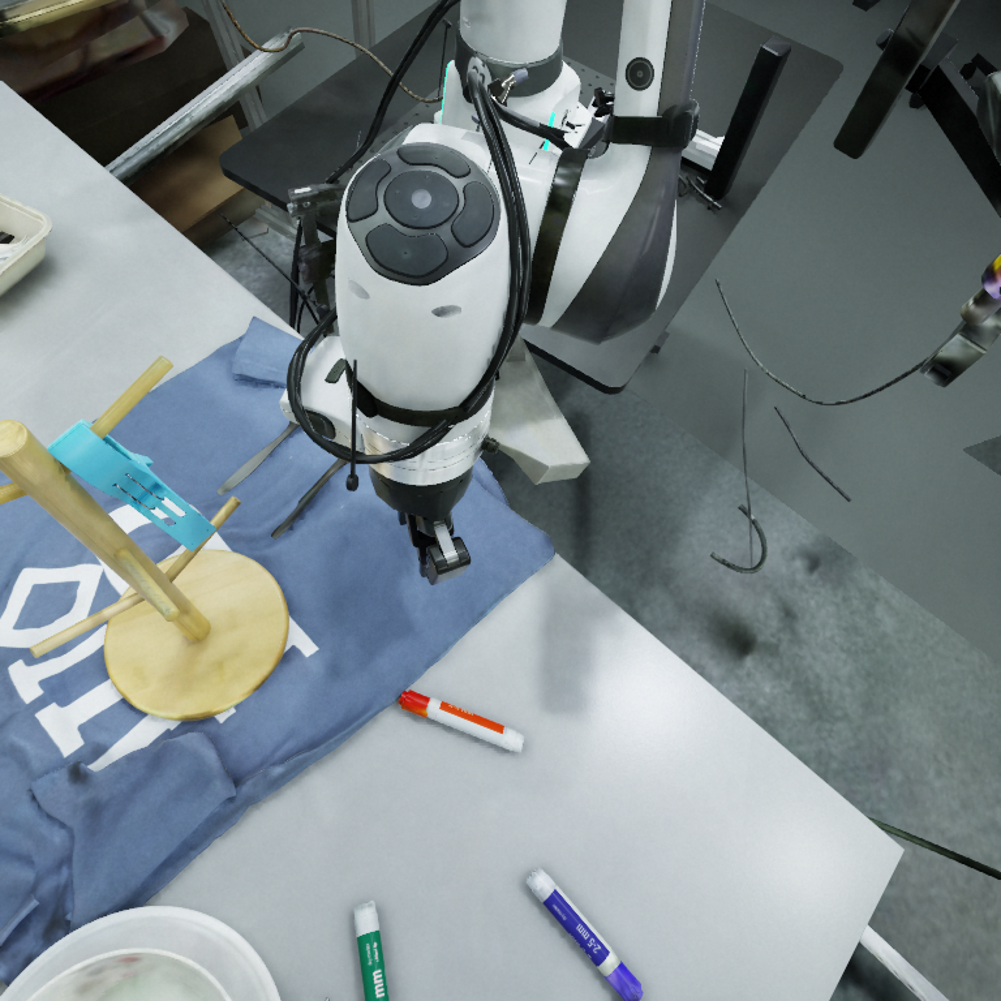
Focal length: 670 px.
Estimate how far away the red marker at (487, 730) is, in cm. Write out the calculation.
Actual size ~ 9.3 cm
Endpoints: (427, 706), (522, 744)
Size in pixels = sqrt((522 - 427)**2 + (744 - 706)**2) = 102 px
Distance = focal length * actual size / size in pixels = 670 * 9.3 / 102 = 61.1 cm
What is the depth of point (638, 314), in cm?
38.5
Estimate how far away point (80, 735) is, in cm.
59.0
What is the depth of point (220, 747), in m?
0.60
